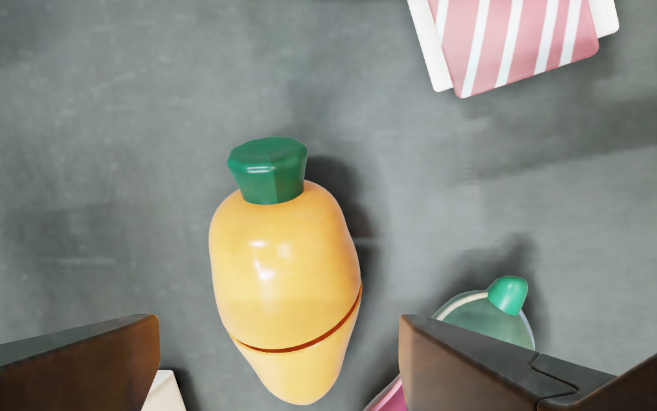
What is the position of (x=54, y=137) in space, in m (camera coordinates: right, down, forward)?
(-0.100, -0.025, 0.178)

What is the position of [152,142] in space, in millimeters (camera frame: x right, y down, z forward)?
(-59, -21, 164)

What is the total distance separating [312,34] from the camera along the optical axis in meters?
0.135

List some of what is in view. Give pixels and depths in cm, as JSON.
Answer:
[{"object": "orange toy carrot", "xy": [265, 291], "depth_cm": 11.4}]

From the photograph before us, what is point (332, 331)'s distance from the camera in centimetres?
12.5

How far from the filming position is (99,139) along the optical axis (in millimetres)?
171

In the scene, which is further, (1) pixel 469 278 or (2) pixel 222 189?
(2) pixel 222 189

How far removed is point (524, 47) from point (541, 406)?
0.217 ft

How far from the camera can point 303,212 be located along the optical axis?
116 millimetres

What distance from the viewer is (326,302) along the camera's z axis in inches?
4.67

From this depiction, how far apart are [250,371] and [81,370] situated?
11.6 cm

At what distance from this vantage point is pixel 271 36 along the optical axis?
0.456 feet

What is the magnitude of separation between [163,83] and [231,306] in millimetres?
78

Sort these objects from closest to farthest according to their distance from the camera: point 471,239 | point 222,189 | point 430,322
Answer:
point 430,322, point 471,239, point 222,189

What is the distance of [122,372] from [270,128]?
0.284ft

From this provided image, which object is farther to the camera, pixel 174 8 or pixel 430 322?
pixel 174 8

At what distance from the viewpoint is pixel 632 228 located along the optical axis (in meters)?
0.121

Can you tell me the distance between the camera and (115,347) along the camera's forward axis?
76 millimetres
